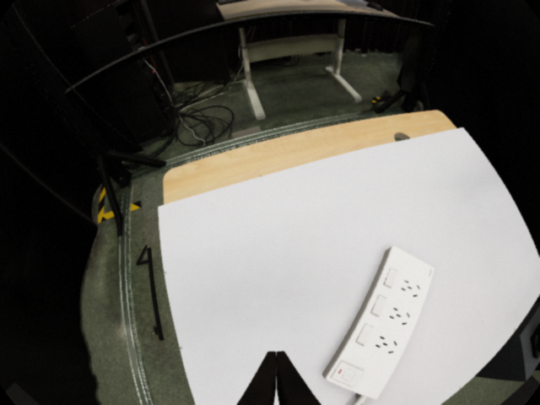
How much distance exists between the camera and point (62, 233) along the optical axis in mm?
810

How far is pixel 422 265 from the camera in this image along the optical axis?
279 mm

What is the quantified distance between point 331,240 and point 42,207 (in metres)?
1.227

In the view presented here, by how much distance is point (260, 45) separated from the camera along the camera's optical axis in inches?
51.38

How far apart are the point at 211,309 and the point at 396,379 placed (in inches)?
11.87

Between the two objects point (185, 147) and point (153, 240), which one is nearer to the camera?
point (153, 240)

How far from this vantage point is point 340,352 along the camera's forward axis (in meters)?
0.239

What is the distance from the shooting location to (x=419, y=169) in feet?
1.290

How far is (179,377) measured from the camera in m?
0.731

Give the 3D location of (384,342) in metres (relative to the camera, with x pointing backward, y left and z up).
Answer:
(-0.234, -0.154, -0.188)

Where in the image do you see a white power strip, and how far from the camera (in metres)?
[355, 369], 0.219 metres

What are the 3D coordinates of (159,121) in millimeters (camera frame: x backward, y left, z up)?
(-1275, 723, 525)

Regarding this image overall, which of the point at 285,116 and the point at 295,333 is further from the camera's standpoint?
the point at 285,116

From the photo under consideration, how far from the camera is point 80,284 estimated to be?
90.9cm

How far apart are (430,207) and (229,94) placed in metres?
1.657

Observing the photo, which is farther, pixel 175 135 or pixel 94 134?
pixel 175 135

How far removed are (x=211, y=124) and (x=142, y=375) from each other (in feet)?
5.079

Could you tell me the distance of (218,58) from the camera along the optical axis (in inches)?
54.23
